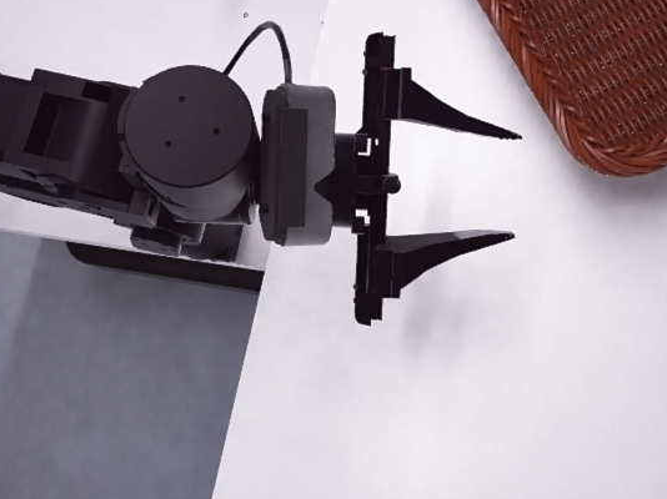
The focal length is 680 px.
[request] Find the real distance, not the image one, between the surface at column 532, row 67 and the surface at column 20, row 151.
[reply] roughly 32.9 cm
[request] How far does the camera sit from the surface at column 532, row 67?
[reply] roughly 46.6 cm
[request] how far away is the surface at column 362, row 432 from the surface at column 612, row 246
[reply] roughly 22.7 cm
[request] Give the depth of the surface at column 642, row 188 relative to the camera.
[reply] roughly 49.4 cm
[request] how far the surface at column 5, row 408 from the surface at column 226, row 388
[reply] roughly 50.5 cm
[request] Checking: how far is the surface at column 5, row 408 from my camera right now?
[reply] roughly 146.9 cm
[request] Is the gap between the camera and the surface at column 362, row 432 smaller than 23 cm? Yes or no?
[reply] no
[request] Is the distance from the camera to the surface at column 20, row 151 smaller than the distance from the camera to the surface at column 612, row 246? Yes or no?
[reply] yes
